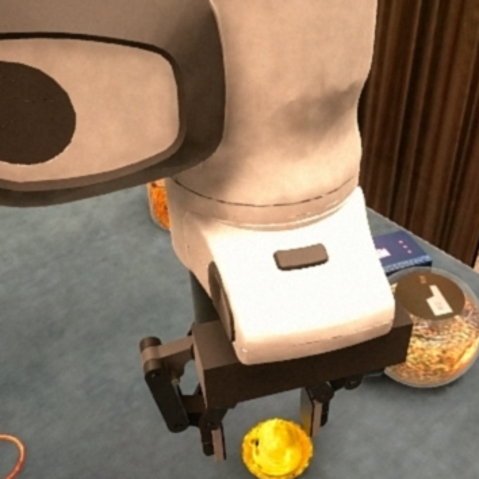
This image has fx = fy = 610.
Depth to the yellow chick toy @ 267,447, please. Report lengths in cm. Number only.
41.1
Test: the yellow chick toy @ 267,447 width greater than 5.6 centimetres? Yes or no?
No
